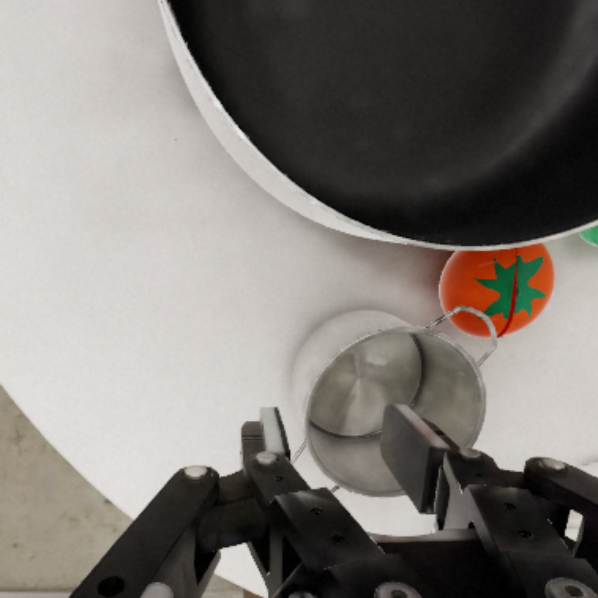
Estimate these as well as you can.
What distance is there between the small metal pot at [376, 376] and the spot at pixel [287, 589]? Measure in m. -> 0.235 m.
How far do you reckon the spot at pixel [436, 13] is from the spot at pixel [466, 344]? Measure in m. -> 0.181 m.
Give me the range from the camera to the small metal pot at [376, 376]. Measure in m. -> 0.303 m.
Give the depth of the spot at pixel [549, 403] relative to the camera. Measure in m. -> 0.331 m.
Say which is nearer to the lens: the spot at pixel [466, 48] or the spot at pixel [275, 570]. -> The spot at pixel [275, 570].
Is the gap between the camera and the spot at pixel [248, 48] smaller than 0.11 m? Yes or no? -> No.
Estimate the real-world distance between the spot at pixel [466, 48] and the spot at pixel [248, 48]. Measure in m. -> 0.114 m.
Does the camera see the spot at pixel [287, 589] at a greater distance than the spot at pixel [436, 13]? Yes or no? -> No.
